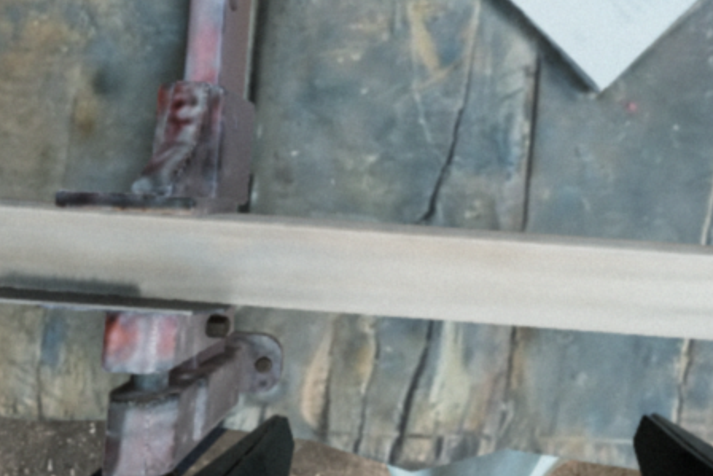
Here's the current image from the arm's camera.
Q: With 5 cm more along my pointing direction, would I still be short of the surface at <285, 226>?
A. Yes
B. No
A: A
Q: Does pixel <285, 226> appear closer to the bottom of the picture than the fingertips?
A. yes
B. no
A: B
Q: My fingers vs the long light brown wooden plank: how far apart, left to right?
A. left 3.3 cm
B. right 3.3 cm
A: A
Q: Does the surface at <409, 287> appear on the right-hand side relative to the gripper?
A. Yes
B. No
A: B
